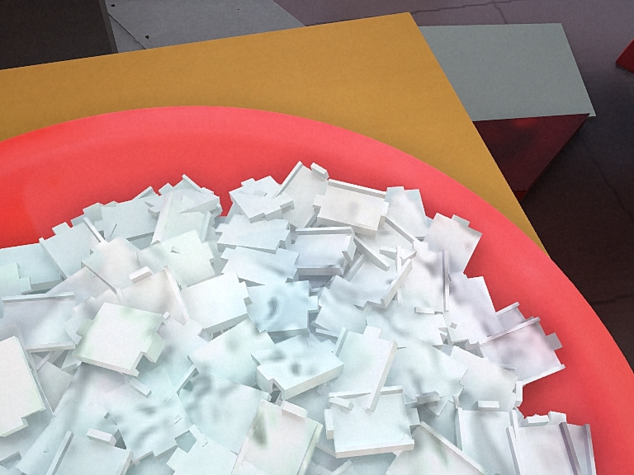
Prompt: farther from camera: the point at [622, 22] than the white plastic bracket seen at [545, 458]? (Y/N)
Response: Y

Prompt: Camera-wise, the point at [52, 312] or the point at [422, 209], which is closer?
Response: Closer: the point at [52, 312]

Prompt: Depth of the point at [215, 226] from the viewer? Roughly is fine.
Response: Somewhere near 0.19 metres.

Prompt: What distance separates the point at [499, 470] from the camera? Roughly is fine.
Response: The camera is 0.14 metres from the point at [499, 470].

